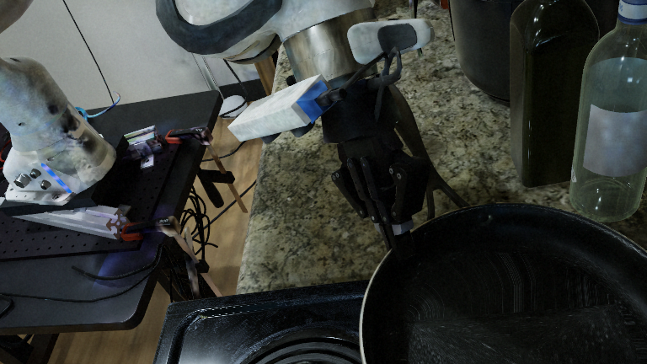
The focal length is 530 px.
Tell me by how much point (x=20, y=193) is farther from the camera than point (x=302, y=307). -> 0.423 m
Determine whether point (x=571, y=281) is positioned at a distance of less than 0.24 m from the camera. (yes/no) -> no
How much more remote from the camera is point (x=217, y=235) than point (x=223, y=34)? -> 1.608 m
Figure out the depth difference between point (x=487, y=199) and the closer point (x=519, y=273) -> 0.166 m
